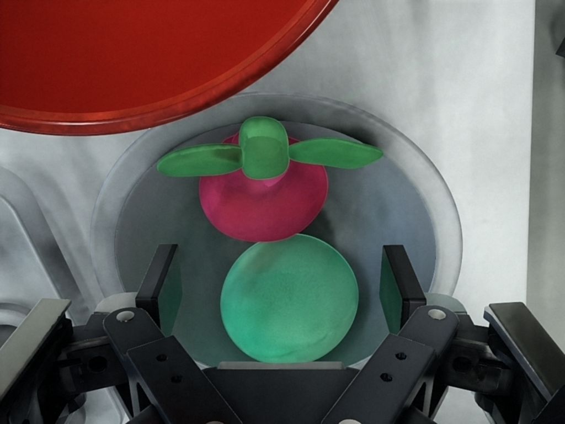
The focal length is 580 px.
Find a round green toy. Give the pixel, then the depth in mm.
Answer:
(311,288), 265 mm

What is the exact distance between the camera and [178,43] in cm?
15.6

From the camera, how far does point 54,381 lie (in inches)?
6.09

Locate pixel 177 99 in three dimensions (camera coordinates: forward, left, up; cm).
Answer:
(14.1, 2.5, 2.7)

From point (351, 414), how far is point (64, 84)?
108mm

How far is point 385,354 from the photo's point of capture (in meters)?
0.136

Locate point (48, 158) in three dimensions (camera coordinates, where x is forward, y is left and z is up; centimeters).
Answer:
(23.6, 9.5, 2.2)

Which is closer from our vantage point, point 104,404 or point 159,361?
point 159,361

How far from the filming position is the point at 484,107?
0.220 metres

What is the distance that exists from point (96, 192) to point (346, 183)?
5.00 inches

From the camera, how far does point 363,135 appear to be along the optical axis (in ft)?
0.741

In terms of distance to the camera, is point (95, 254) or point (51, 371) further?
point (95, 254)

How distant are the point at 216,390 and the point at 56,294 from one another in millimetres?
153

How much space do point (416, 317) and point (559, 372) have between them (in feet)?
0.126

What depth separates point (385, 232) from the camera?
0.301m

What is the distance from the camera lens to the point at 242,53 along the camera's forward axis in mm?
140

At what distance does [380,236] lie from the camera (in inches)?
11.98

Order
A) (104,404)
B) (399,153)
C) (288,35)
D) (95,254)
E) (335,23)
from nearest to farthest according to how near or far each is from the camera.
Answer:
1. (288,35)
2. (335,23)
3. (399,153)
4. (95,254)
5. (104,404)
